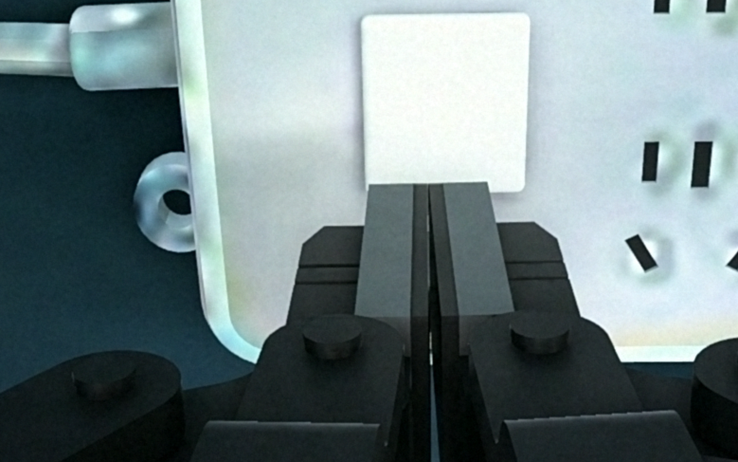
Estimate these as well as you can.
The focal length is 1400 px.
range to the point at 588,69 ... 18.4 centimeters
further back: the point at 350,329 or the point at 327,175 ... The point at 327,175
the point at 115,425 camera distance ... 10.8 centimeters
farther from lens, the point at 45,414 or the point at 243,274 ... The point at 243,274
sensor-to-point at 672,82 distance ... 18.4 centimeters
dist the point at 350,329 to the point at 243,274 ... 8.6 centimeters
